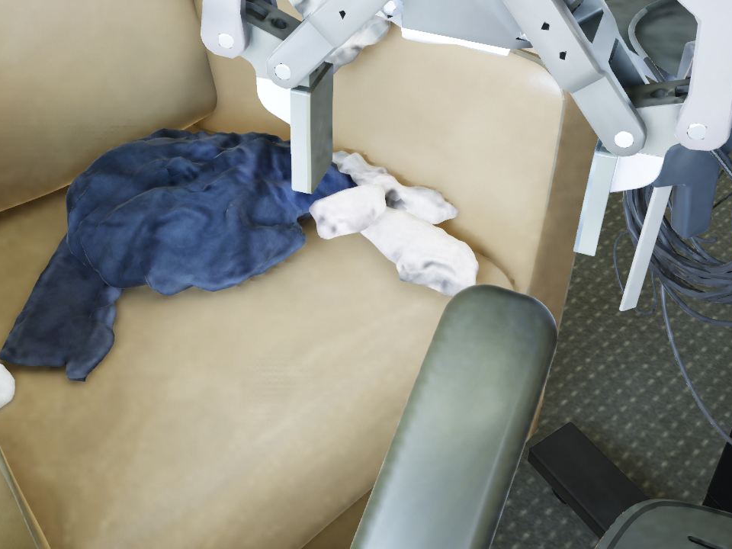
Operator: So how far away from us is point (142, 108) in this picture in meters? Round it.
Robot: Its depth is about 1.16 m.
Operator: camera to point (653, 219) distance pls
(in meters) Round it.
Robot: 0.79 m or so.
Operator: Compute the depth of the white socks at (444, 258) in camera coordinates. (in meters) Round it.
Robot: About 0.95 m.
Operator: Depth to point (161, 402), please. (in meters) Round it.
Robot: Maybe 0.82 m.
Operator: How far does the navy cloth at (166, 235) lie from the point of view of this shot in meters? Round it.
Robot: 0.92 m, roughly.
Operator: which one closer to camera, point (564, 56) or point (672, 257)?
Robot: The closer one is point (564, 56).
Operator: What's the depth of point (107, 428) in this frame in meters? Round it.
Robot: Its depth is about 0.80 m.
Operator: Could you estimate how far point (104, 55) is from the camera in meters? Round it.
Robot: Its depth is about 1.10 m.
